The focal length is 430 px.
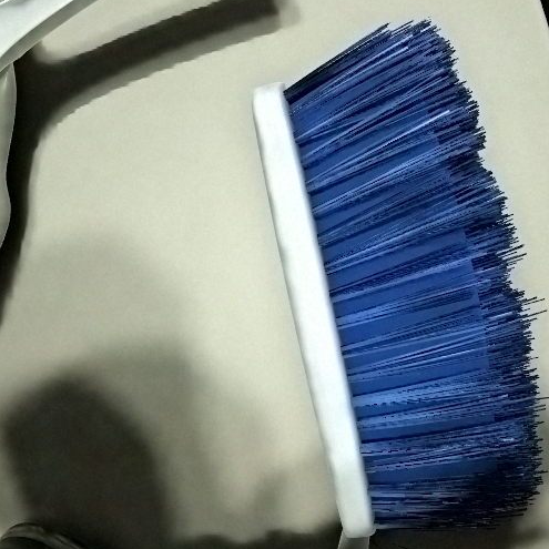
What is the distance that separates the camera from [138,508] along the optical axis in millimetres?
170

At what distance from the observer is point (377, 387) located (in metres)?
0.122

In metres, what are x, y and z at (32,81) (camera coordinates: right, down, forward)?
(-0.134, -0.104, 0.192)

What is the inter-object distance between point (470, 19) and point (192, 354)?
0.190 meters

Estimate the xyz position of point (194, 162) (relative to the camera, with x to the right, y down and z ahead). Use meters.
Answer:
(-0.034, -0.046, 0.172)

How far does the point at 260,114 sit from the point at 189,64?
0.077 meters

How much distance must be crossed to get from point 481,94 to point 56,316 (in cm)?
21.1

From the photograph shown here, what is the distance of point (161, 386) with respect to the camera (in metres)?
0.170

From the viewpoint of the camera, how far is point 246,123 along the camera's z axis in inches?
6.65

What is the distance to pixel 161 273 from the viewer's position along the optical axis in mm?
172

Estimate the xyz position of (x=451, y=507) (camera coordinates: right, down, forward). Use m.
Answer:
(0.056, 0.076, 0.115)

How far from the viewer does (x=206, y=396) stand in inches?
6.56

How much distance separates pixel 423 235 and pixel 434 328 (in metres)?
0.026

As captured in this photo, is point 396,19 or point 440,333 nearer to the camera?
point 440,333

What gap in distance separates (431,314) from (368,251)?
26 mm

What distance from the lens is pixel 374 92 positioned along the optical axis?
120 mm

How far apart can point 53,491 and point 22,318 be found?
0.088m

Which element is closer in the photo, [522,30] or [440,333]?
[440,333]

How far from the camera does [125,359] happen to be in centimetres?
17.4

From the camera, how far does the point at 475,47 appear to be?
153mm
